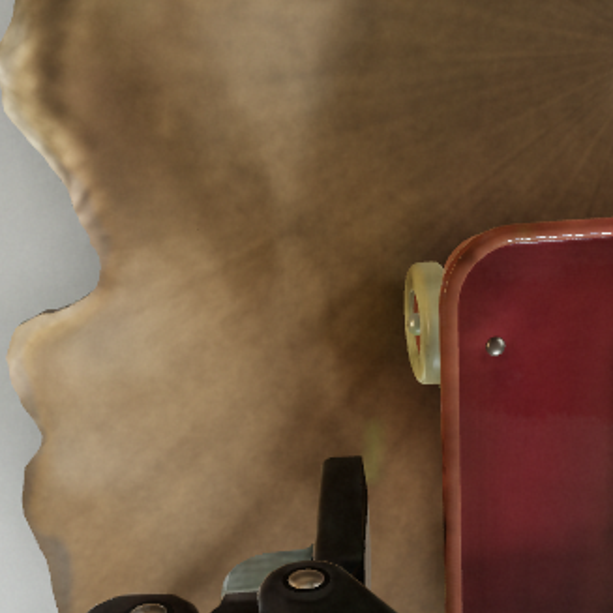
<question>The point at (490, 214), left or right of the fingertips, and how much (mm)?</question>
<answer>12 mm to the left</answer>
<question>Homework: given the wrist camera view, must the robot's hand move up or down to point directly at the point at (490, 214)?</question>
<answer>Up</answer>
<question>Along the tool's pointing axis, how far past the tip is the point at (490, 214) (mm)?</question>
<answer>24 mm</answer>
